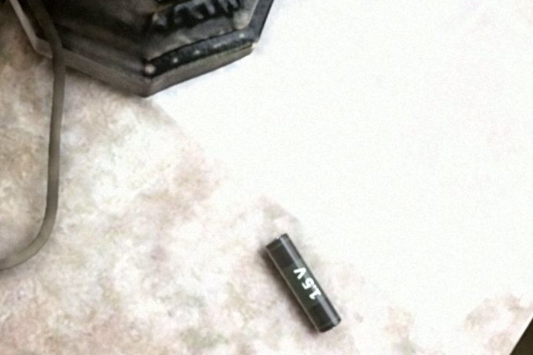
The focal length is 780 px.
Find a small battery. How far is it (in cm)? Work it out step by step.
Location: (286, 266)
Edges: (274, 238), (332, 329)
Apparent size = √((332 - 274)² + (329 - 238)²) = 108 px
Real size ≈ 5.0 cm
Distance from the camera = focal length · real size / apparent size = 780 · 5.0 / 108 = 36.1 cm
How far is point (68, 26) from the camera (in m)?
0.336
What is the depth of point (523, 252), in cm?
39.7
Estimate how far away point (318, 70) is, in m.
0.380
